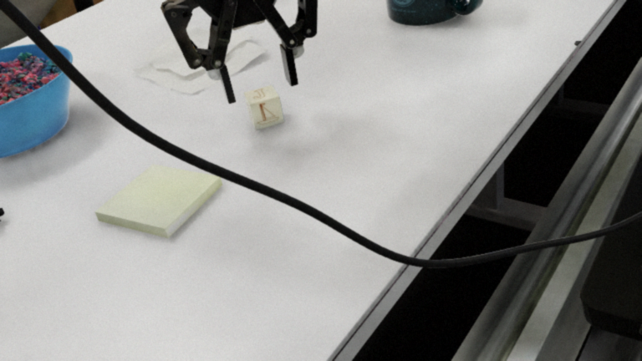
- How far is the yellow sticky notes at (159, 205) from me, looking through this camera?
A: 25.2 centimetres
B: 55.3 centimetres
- B
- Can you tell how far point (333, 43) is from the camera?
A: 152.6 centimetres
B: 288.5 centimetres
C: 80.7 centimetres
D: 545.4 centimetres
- C
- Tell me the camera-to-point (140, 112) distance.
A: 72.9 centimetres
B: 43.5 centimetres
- A
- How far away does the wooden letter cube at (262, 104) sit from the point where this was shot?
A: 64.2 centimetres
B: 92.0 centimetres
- A
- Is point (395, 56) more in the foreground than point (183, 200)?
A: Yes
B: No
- B
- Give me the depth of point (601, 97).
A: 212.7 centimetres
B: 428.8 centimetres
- A
